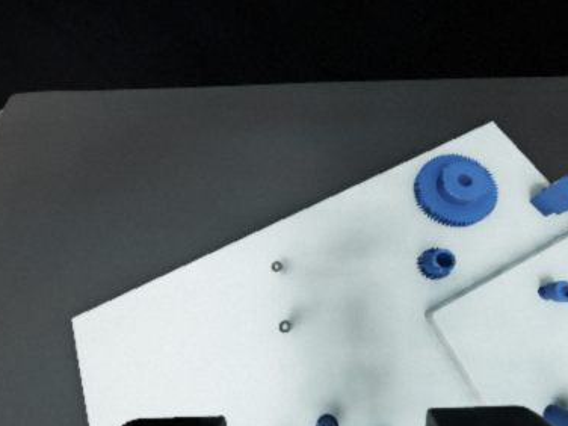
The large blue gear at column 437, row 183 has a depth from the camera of 6.7in.
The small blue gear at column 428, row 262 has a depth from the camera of 5.8in.
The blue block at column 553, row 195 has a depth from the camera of 5.7in.
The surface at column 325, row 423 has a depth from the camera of 4.9in.
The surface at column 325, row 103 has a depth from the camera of 9.6in.
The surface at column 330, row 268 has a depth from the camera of 6.8in.
